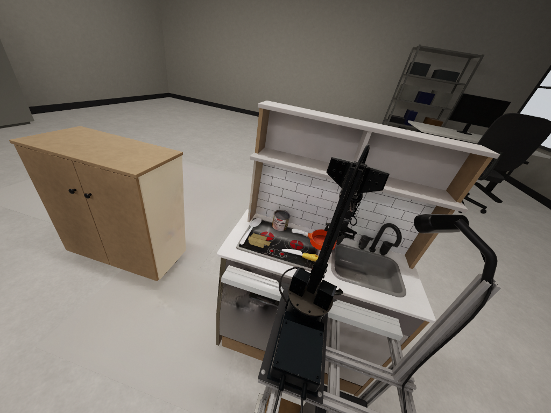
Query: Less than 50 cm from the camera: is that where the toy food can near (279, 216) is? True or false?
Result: False.
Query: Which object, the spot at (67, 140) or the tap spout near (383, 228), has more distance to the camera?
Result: The spot at (67, 140).
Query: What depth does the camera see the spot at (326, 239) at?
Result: 42.6 cm.
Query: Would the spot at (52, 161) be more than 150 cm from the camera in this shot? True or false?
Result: False.
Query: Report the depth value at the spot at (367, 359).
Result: 80.8 cm.
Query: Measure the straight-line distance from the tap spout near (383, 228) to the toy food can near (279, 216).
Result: 37.9 cm.
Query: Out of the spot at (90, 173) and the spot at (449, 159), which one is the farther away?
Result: The spot at (90, 173).
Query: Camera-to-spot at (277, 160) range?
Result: 70.4 cm.
